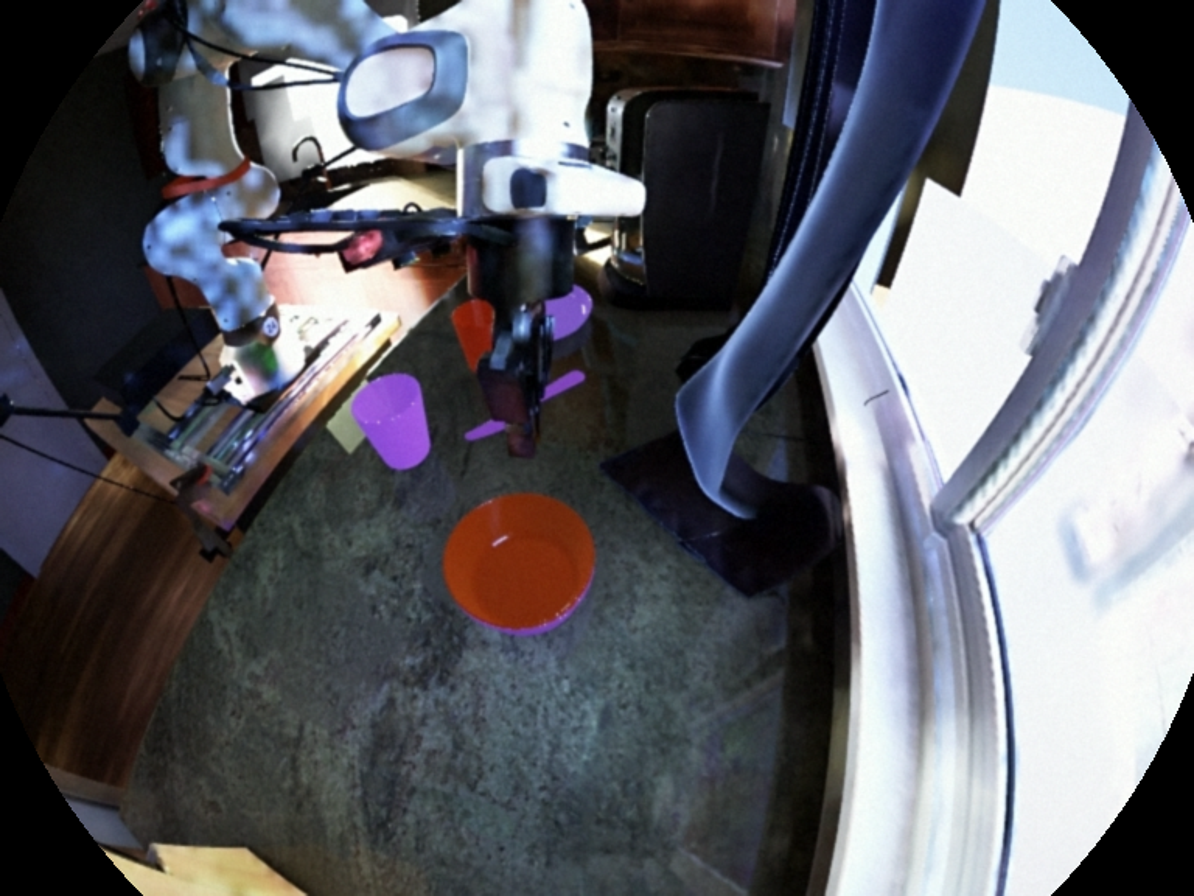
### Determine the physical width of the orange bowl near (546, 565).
11.7 centimeters

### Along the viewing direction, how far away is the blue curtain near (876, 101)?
15.3 centimeters

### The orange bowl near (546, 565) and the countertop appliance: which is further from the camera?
the countertop appliance

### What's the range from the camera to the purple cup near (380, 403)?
44.6 centimeters

